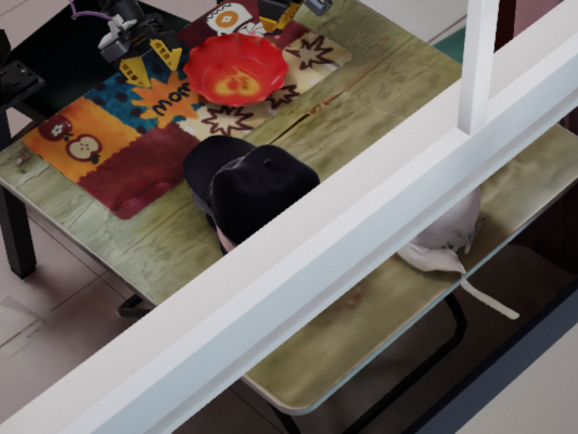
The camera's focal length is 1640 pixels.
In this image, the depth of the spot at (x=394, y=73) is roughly 3.14 metres.
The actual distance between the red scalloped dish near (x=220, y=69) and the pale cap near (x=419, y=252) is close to 0.60 metres.
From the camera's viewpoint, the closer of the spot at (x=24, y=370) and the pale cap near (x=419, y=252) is the pale cap near (x=419, y=252).
